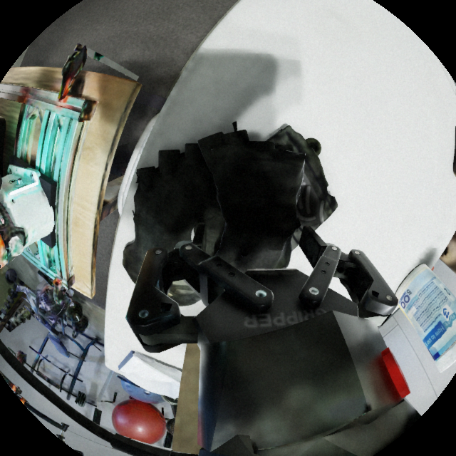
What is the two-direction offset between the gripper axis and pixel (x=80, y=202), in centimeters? 34.8 left, 1.6 down
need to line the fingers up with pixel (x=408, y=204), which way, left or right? right
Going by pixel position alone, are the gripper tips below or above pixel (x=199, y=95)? below
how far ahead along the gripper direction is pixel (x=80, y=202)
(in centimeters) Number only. 16.2
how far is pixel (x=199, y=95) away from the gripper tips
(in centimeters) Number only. 13.1
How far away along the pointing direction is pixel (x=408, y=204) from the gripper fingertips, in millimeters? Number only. 14
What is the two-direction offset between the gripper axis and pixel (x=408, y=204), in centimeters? 23.8 right, 2.7 up
